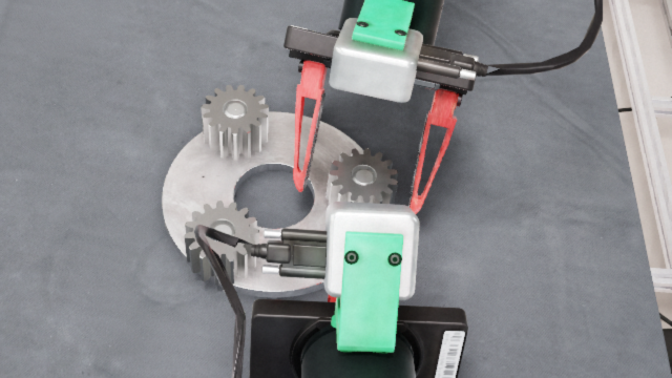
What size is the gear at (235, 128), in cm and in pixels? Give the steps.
Physical size ≈ 4.5 cm
Edges: (235, 90), (235, 160)
Size in the image = 160 - 90 = 70 px
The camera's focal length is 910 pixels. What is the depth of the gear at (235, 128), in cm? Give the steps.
Depth = focal length · physical size / size in the image = 910 · 4.5 / 70 = 58.5 cm
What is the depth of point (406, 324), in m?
0.45
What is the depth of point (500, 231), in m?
0.57
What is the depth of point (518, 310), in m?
0.54
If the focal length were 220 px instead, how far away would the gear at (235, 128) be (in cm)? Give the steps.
Depth = focal length · physical size / size in the image = 220 · 4.5 / 70 = 14.1 cm
